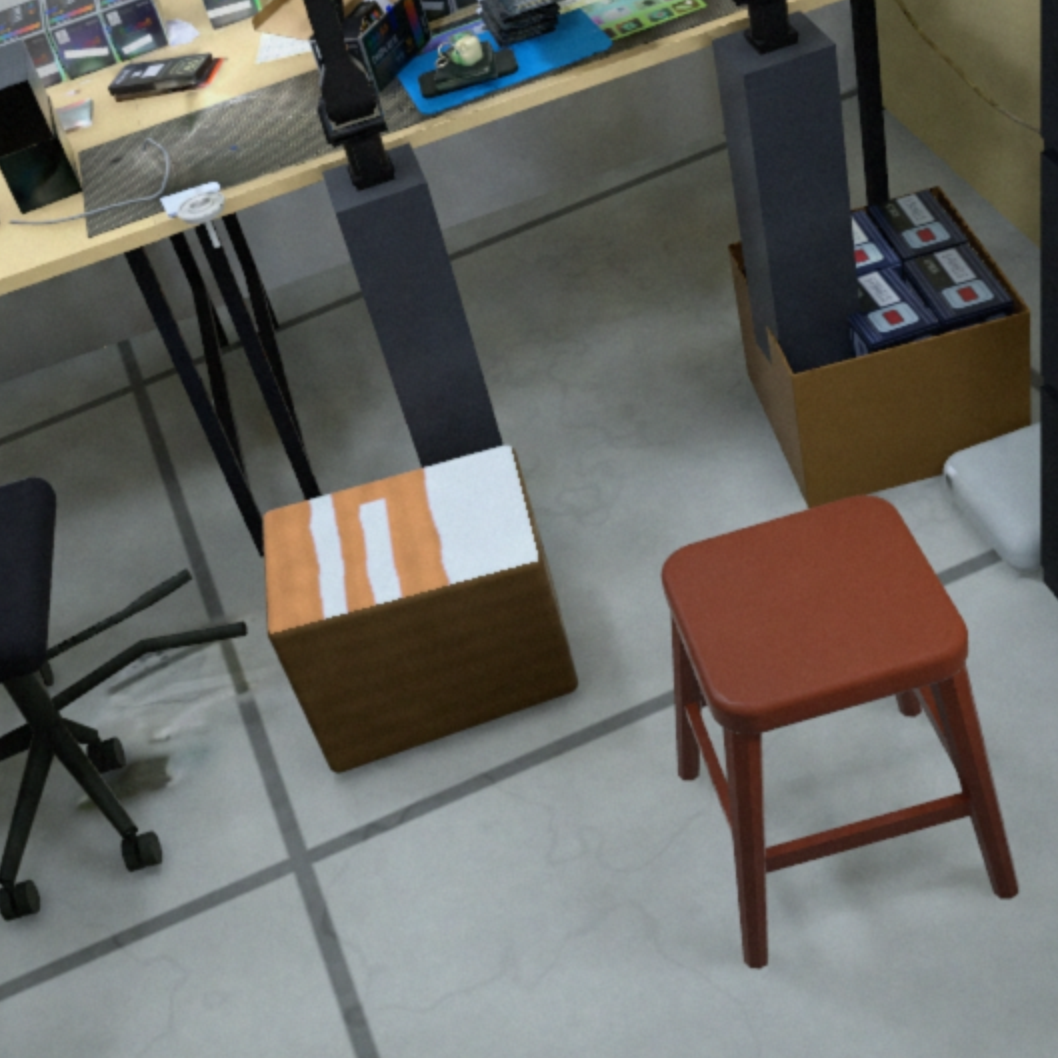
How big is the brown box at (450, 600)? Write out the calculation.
Actual size ~ 42.1 cm
Opposite edges: (274, 650), (550, 572)
Size in the image = sqrt((550 - 274)**2 + (650 - 572)**2) = 287 px
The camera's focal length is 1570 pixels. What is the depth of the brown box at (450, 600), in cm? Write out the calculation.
Distance from the camera = focal length * actual size / size in the image = 1570 * 42.1 / 287 = 230.3 cm
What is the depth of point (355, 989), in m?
2.211
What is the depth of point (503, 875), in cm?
229.0
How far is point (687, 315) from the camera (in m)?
3.195
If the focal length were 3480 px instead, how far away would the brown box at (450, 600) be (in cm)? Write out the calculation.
Distance from the camera = focal length * actual size / size in the image = 3480 * 42.1 / 287 = 510.5 cm
